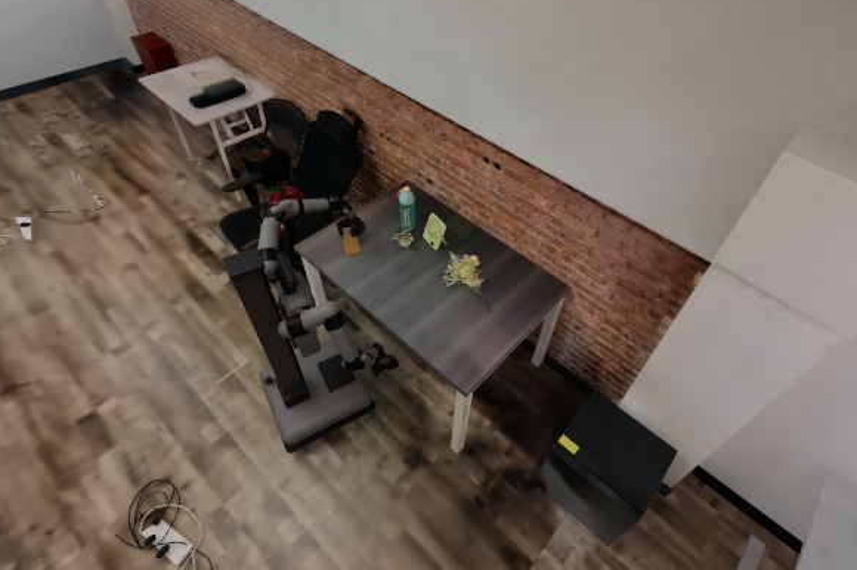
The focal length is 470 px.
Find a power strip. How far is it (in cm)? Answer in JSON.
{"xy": [164, 538], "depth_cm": 217.5}
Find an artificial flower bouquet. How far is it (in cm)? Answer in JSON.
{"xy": [469, 266], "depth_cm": 236.1}
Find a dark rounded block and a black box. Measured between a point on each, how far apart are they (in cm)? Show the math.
Dark rounded block: at (226, 95), depth ≈ 334.8 cm
Black box: at (594, 465), depth ≈ 211.1 cm
Gap in the image plane ≈ 309.4 cm
Depth gap = 334.8 - 211.1 = 123.7 cm
Total distance = √(gap in the image plane² + depth gap²) = √(309.4² + 123.7²) = 333.2 cm
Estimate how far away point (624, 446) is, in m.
2.182
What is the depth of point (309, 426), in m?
2.405
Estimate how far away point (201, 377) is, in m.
2.746
